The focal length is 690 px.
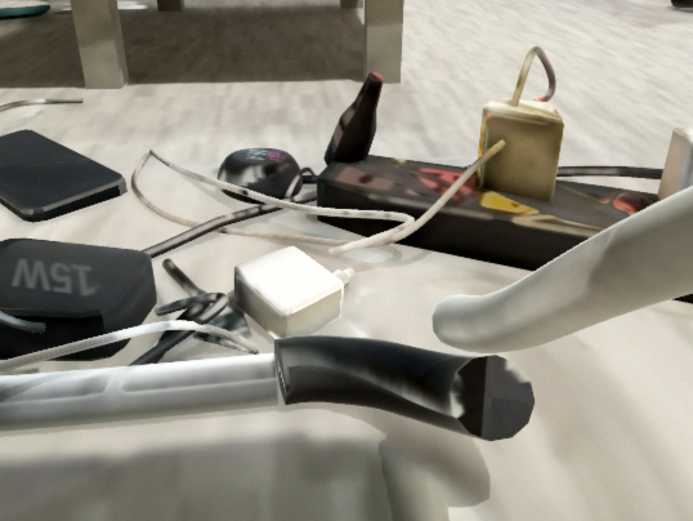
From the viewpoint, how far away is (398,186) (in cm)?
44.2

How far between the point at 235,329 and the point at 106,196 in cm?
19.9

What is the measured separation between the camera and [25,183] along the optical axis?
1.651ft

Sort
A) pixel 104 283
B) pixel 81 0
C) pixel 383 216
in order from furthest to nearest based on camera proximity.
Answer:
1. pixel 81 0
2. pixel 383 216
3. pixel 104 283

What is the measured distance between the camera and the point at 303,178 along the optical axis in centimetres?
51.4

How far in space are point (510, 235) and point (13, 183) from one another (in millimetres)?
357

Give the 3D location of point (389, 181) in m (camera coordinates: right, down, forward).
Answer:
(0.028, -0.051, 0.448)

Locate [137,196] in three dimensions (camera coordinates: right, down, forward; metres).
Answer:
(-0.152, -0.046, 0.498)

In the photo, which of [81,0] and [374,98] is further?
[81,0]

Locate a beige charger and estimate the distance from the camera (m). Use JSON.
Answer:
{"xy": [528, 157], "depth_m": 0.412}

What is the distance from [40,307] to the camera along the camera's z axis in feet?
1.069

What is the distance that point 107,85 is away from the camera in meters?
0.745

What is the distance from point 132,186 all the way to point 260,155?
0.099 meters

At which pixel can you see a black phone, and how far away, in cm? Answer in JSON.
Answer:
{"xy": [62, 177], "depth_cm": 51.1}

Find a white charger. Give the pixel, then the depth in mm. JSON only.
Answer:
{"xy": [280, 286], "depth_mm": 352}

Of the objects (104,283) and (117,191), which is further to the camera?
(117,191)

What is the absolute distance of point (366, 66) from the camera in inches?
29.74

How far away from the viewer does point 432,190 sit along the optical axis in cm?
43.6

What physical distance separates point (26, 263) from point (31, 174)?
0.602 feet

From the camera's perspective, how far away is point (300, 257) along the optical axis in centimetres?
37.8
